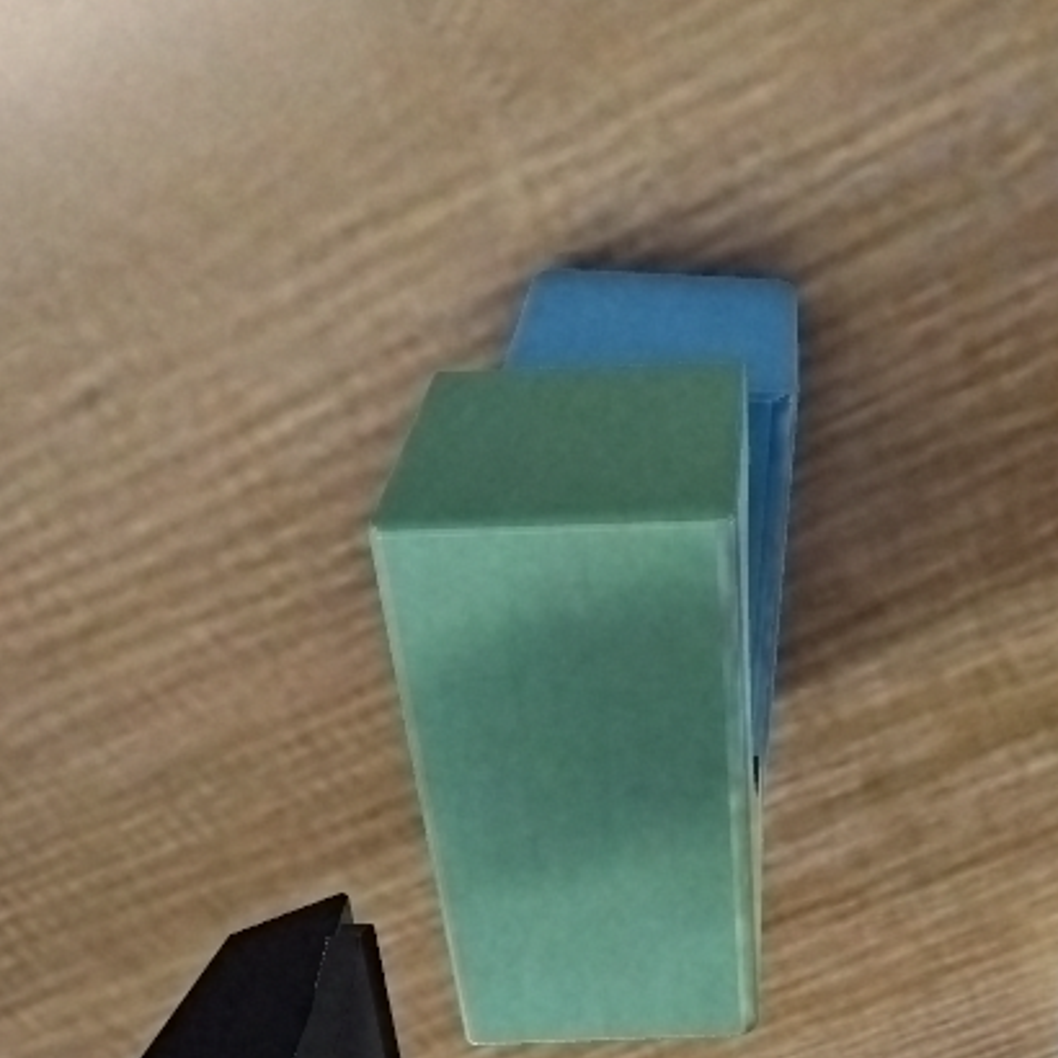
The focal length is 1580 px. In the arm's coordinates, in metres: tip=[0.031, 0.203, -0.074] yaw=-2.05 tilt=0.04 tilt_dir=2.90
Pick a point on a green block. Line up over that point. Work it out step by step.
Green block: at (625, 563)
Where the gripper would land: (738, 819)
Gap right in the image: about -0.010 m
Gap up in the image: about 0.028 m
Image right, in the arm's axes = (cos(yaw), sin(yaw)) = (cos(-2.05), sin(-2.05)) = (-0.461, -0.887)
Image up, in the arm's axes = (-sin(yaw), cos(yaw)) = (0.887, -0.461)
Move = gap right * image right + gap up * image up = -0.010 * (-0.461, -0.887) + 0.028 * (0.887, -0.461) = (0.029, -0.004) m
New position = tip + move = (0.031, 0.203) + (0.029, -0.004) = (0.060, 0.199) m
Distance to move = sqrt(0.029^2 + (-0.004)^2) = 0.029 m
Lined up before moving (within 0.02 m)? 0.029 >= 0.02, so no
